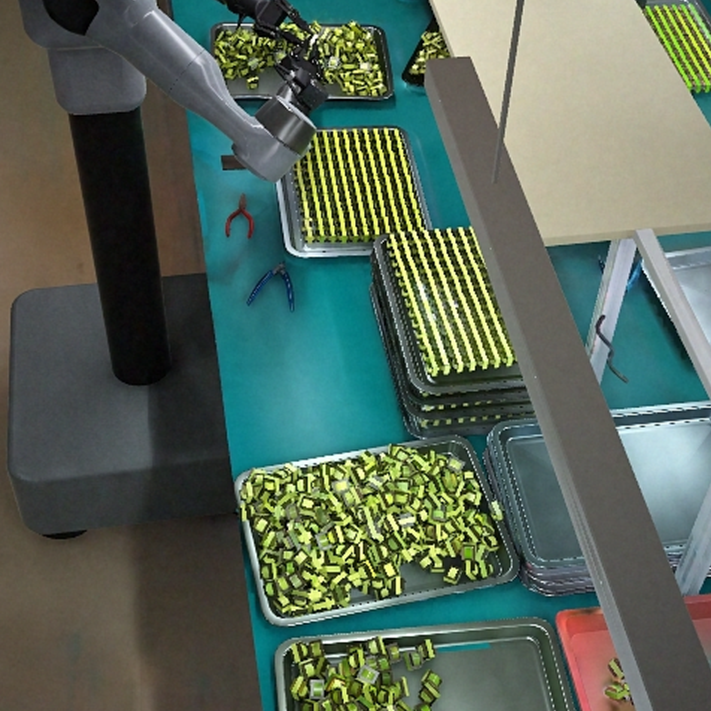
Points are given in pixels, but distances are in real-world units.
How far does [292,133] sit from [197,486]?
1026 millimetres

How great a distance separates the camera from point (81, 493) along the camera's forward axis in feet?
8.409

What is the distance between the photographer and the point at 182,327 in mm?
2801

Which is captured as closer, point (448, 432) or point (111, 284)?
point (448, 432)

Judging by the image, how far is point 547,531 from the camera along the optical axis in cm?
179.4

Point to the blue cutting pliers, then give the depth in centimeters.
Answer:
[289,292], 217.2 centimeters

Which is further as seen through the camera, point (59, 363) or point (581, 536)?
point (59, 363)

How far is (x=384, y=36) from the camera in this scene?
271.5 cm

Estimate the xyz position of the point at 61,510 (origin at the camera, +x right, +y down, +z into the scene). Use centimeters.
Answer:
(-61.5, 32.4, 259.3)

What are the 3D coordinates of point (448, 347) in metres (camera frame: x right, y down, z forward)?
(0.147, -0.013, 1.941)

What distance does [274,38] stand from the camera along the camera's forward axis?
2.454 metres

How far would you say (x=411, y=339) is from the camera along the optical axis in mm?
1995

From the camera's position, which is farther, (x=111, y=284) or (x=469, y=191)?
(x=111, y=284)

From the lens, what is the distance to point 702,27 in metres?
2.775

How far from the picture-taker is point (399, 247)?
2105 millimetres

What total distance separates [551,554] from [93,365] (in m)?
1.305

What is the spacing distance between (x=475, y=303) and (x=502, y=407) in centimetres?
17.4

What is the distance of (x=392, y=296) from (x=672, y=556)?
2.018ft
